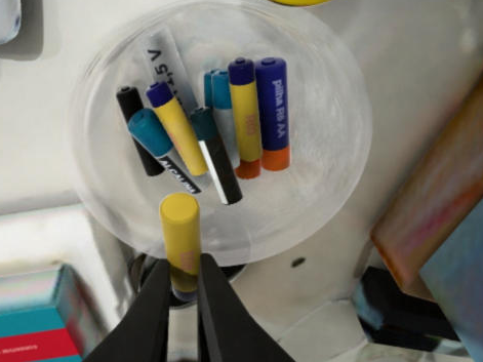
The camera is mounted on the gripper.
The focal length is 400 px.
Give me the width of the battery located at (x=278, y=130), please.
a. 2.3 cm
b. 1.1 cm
b
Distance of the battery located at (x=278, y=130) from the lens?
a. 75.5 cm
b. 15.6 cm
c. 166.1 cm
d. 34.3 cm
b
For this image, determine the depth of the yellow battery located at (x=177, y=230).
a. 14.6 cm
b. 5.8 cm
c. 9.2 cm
c
